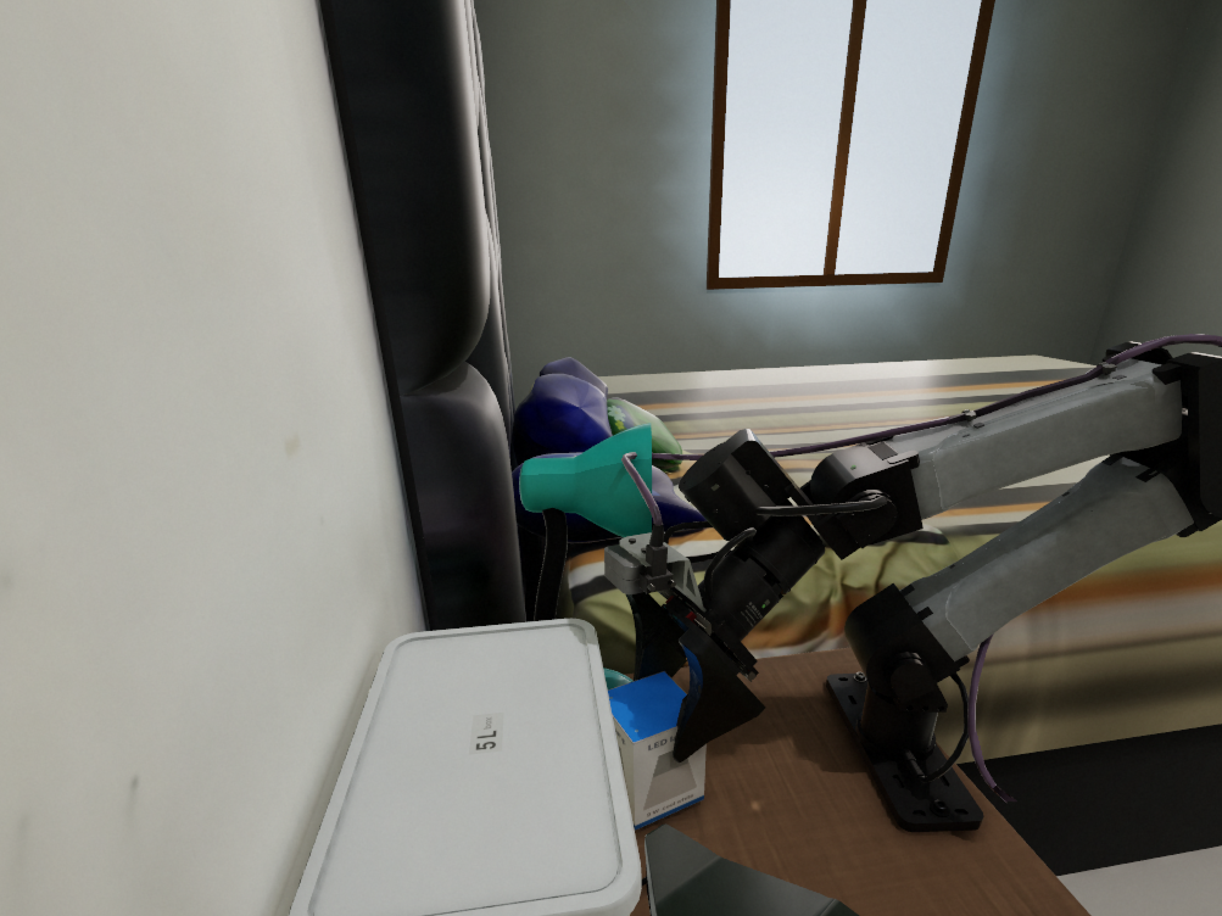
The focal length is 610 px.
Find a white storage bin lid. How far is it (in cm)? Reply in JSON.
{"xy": [437, 849], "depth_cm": 31.2}
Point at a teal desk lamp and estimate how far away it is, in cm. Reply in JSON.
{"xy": [552, 582], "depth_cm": 56.3}
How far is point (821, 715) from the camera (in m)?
0.634
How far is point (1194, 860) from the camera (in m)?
1.083
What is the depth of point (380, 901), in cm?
28.7
